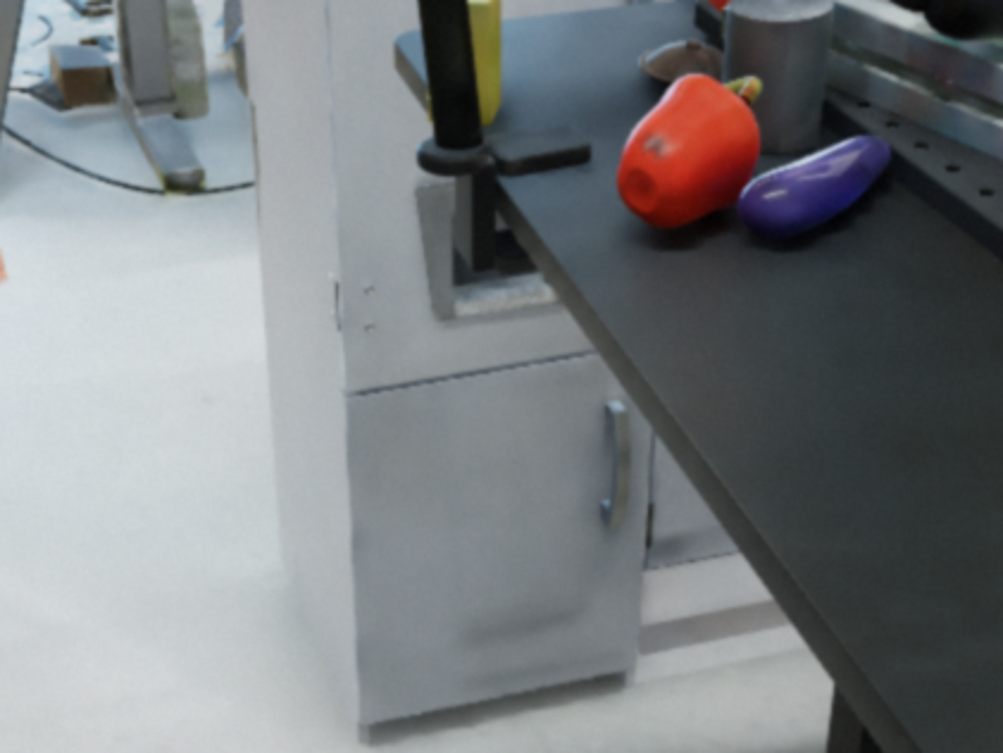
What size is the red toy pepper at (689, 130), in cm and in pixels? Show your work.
True size ≈ 6.3 cm
Edge pixels: (686, 223), (691, 74)
Size in pixels = √((691 - 686)² + (223 - 74)²) = 149 px
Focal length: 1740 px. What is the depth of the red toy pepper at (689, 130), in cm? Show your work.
Distance = focal length · true size / size in pixels = 1740 · 6.3 / 149 = 73.6 cm
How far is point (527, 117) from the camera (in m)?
0.826
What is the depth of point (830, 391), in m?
0.596
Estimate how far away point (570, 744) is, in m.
1.497
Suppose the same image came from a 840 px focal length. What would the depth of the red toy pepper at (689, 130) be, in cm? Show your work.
Distance = focal length · true size / size in pixels = 840 · 6.3 / 149 = 35.5 cm
